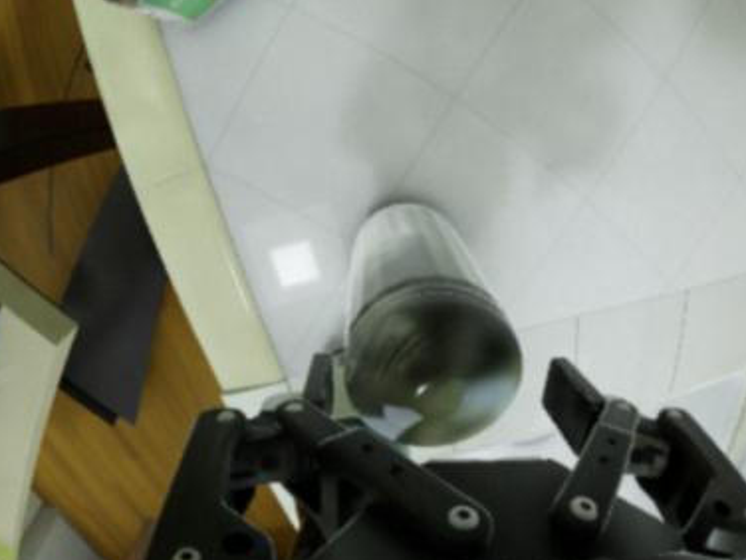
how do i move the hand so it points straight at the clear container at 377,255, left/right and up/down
2.4 centimetres to the left, then 3.7 centimetres up.
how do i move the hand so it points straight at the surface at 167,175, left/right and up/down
15.4 centimetres to the left, then 7.7 centimetres up.
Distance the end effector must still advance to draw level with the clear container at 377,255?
About 3.4 centimetres.
